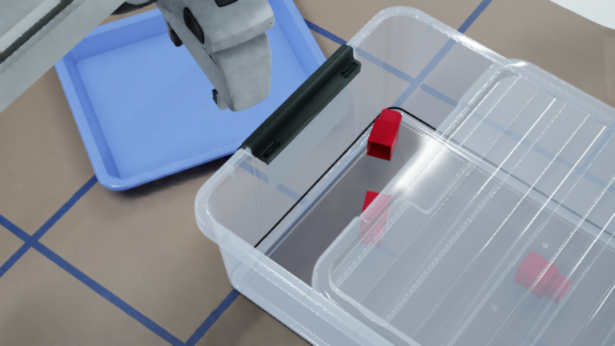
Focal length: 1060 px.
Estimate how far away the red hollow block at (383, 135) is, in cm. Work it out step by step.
Physical size: about 6.5 cm
Edges: (376, 157), (392, 109)
Size in the image = sqrt((392 - 376)^2 + (157 - 109)^2) = 51 px
Distance = focal length * physical size / size in the image = 1060 * 6.5 / 51 = 135.1 cm
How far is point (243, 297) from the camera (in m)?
1.23
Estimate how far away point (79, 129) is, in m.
1.33
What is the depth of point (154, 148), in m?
1.35
